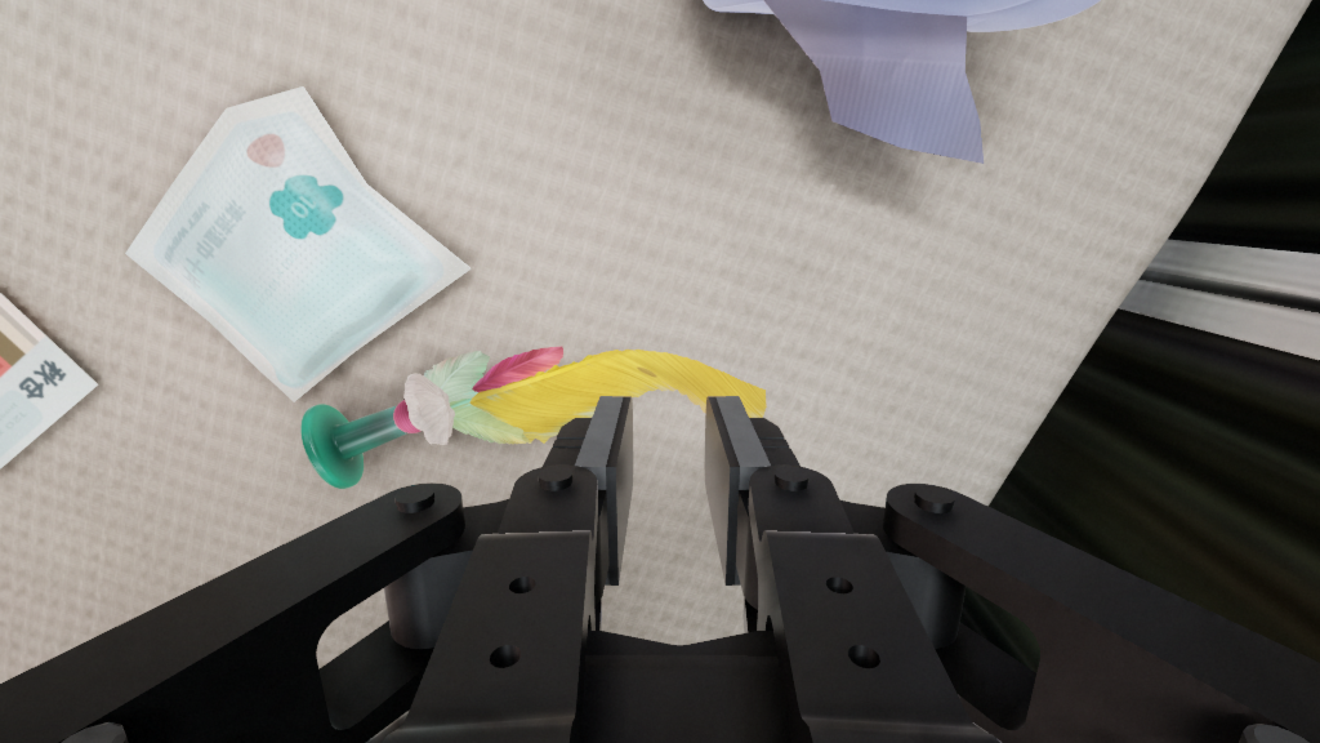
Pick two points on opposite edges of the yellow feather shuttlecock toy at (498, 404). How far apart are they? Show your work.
Actual size ≈ 16.6 cm
Edges: (301, 438), (713, 368)
Size in the image = √((713 - 301)² + (438 - 368)²) = 418 px
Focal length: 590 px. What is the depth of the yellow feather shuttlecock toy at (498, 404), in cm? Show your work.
Depth = focal length × actual size / size in the image = 590 × 16.6 / 418 = 23.4 cm
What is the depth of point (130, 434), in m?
0.26
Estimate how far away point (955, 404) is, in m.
0.26
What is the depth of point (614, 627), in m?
0.30
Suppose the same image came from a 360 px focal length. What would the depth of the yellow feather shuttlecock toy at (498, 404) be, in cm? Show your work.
Depth = focal length × actual size / size in the image = 360 × 16.6 / 418 = 14.3 cm
